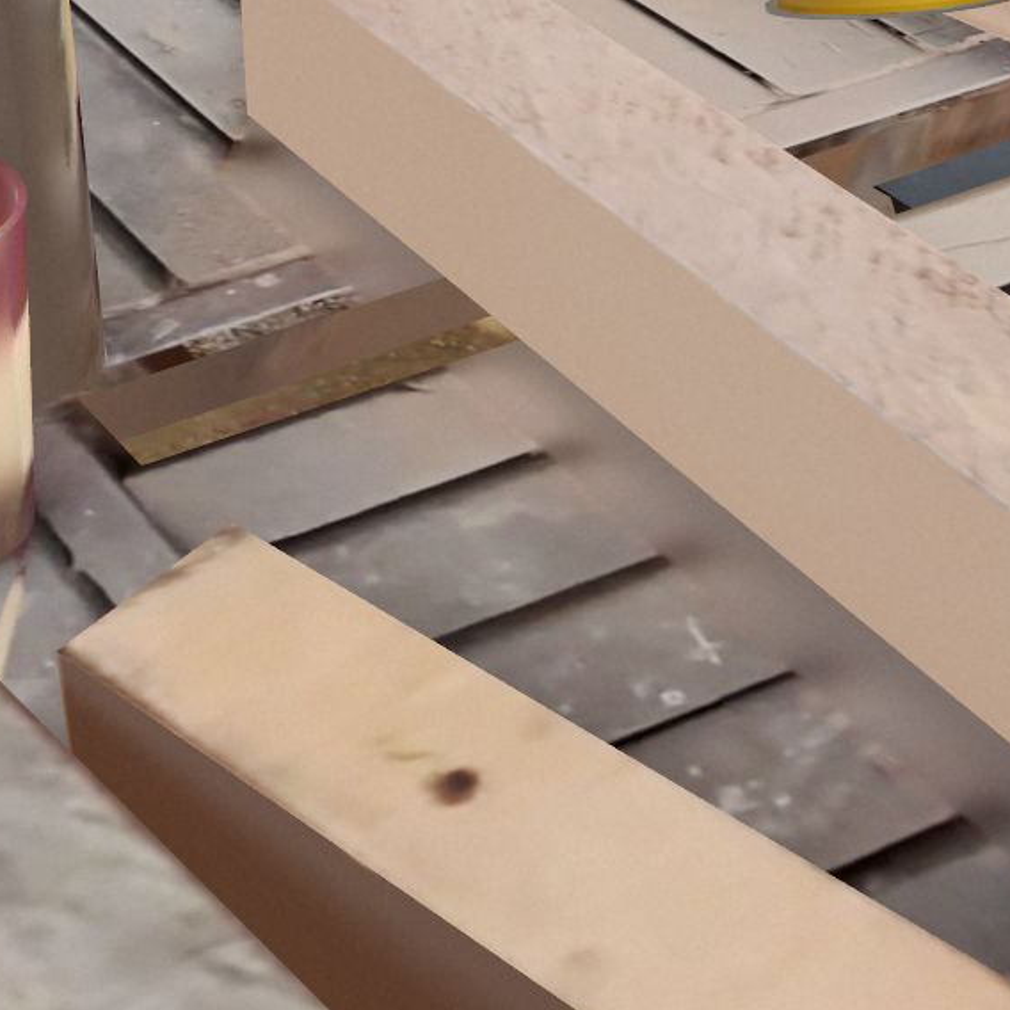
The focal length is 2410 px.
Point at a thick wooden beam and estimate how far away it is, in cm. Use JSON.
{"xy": [500, 136], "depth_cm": 85.2}
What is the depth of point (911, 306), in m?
0.750
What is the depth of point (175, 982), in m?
0.549
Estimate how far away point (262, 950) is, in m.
0.555
